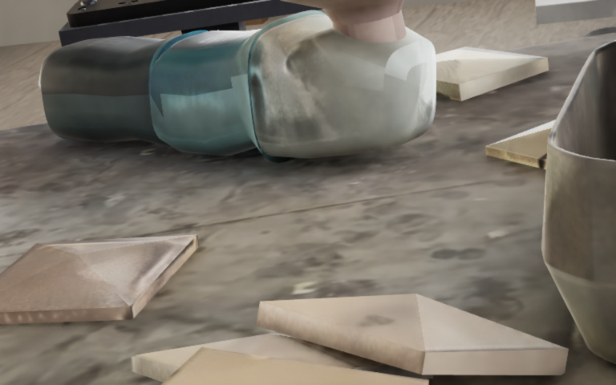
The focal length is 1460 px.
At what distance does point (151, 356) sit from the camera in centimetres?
45.5

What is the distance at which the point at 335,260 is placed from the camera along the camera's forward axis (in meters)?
0.58

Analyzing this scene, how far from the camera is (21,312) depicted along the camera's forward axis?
562mm

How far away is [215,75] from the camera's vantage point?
2.310ft

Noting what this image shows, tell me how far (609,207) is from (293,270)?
0.17 meters

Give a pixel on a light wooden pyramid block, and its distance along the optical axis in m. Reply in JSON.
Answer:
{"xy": [489, 70], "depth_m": 0.787}

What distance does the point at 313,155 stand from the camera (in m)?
0.68

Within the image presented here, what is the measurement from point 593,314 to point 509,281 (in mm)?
89

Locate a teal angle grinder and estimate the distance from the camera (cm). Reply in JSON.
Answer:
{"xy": [330, 63], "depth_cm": 65.9}

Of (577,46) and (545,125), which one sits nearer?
(545,125)

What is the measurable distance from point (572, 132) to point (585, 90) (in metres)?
0.04

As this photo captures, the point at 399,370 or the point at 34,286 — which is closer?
the point at 399,370

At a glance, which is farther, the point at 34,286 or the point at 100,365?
the point at 34,286

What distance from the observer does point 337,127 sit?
66.7cm

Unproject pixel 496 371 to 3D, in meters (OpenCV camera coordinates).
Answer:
(0.055, 0.053, 0.430)

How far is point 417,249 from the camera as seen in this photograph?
0.57 metres

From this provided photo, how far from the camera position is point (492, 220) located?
0.59 meters

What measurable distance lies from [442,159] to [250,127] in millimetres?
92

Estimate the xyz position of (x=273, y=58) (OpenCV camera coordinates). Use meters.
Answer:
(-0.016, -0.062, 0.674)
